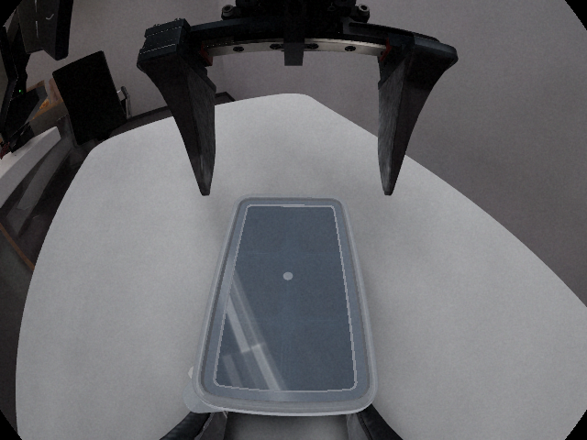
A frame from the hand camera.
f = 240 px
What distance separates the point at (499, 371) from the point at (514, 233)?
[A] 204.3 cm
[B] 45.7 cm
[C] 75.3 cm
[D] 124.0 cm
[B] 45.7 cm
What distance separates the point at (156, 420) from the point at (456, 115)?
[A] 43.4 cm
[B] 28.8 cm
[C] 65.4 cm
[C] 65.4 cm
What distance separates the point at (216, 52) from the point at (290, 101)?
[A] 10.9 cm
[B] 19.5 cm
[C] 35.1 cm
[C] 35.1 cm
